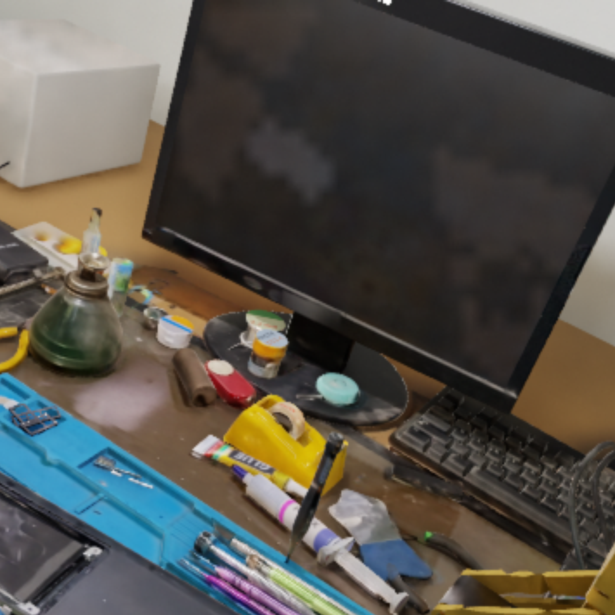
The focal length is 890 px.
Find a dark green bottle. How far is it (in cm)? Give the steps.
Location: (90, 340)
Edges: (31, 322), (122, 343)
Apparent size = sqrt((122 - 31)**2 + (343 - 322)**2) = 93 px
Real size ~ 8.4 cm
Distance = focal length * real size / apparent size = 890 * 8.4 / 93 = 80.4 cm
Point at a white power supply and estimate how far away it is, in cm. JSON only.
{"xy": [99, 111], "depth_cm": 117.6}
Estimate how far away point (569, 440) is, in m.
0.962
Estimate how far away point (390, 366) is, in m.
0.967
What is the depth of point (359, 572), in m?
0.673
